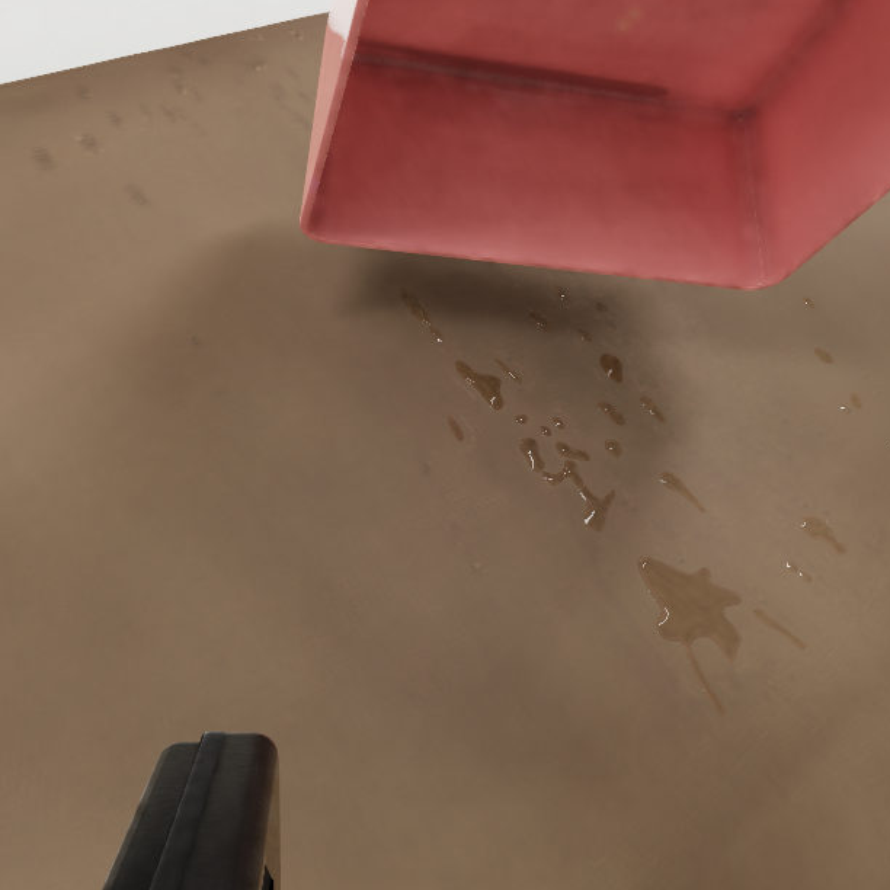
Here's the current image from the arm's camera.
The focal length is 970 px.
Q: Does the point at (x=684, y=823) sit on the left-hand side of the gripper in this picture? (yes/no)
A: no
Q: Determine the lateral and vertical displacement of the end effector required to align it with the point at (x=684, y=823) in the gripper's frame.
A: right: 15.8 cm and down: 14.8 cm
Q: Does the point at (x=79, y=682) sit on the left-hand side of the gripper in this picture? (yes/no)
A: yes
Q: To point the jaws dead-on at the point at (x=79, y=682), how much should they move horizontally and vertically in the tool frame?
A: left: 9.1 cm and down: 7.8 cm
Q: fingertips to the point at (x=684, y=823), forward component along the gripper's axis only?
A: 30.3 cm
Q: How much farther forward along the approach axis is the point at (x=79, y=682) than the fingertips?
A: 28.2 cm
